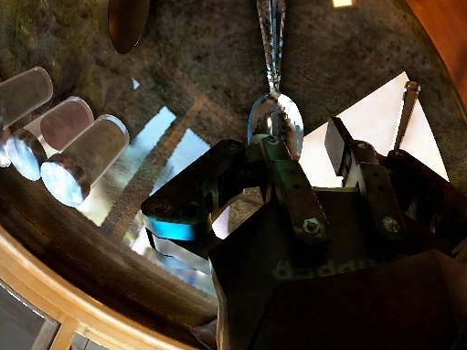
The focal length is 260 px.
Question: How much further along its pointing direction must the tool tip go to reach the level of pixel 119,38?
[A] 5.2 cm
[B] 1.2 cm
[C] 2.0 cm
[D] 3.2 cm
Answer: D

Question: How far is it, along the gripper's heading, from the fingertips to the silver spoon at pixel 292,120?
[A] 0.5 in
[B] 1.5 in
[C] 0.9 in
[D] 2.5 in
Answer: B

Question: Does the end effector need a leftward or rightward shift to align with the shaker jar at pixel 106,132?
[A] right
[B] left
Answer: B

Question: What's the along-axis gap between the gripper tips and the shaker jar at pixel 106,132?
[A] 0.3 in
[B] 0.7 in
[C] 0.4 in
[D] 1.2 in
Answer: D

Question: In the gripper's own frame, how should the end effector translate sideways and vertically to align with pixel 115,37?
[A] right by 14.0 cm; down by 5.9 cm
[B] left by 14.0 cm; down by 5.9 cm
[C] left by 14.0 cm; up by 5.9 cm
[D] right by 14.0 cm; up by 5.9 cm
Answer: C

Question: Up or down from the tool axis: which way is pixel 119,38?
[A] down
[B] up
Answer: B

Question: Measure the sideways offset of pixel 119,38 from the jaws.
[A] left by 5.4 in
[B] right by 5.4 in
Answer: A

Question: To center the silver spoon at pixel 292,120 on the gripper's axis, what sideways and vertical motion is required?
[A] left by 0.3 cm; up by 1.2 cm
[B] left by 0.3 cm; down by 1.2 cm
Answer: B

